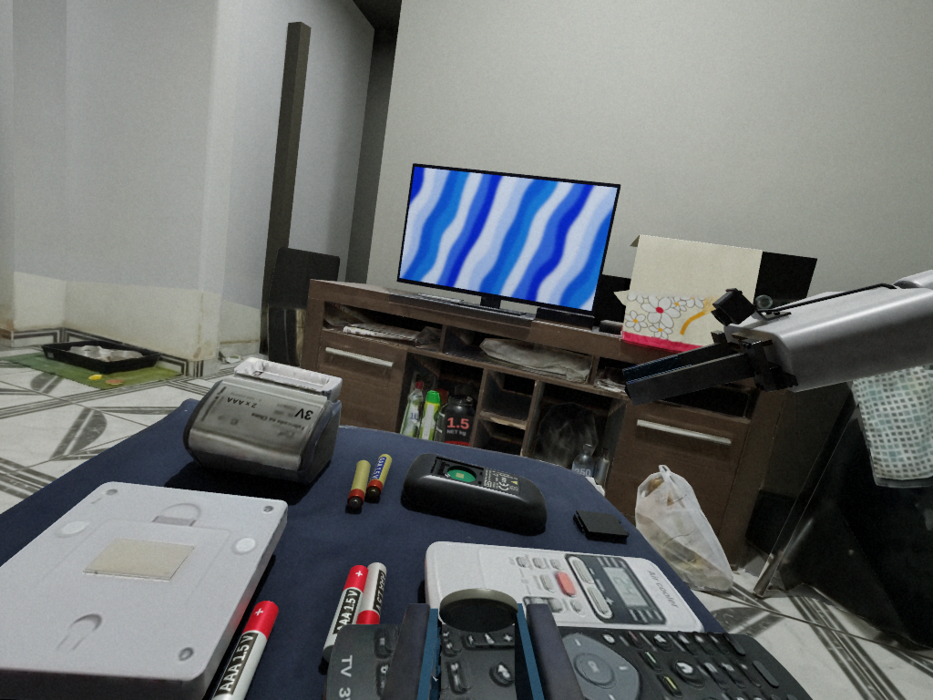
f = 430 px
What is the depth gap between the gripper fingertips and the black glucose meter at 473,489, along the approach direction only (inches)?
6.5in
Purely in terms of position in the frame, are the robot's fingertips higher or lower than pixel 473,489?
lower
